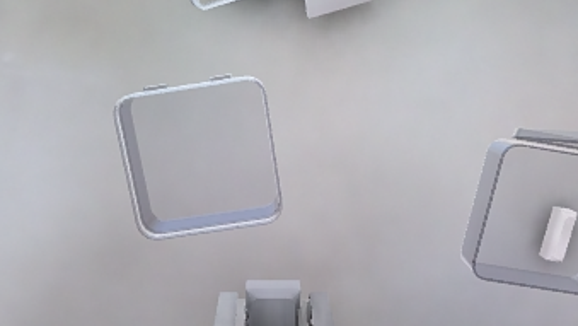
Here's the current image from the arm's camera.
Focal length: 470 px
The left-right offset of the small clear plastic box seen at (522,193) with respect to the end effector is 103 mm right.
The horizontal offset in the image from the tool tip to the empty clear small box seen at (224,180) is 17 mm left.
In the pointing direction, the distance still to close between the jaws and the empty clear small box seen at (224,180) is 59 mm.
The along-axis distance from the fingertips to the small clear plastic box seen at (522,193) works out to 70 mm.
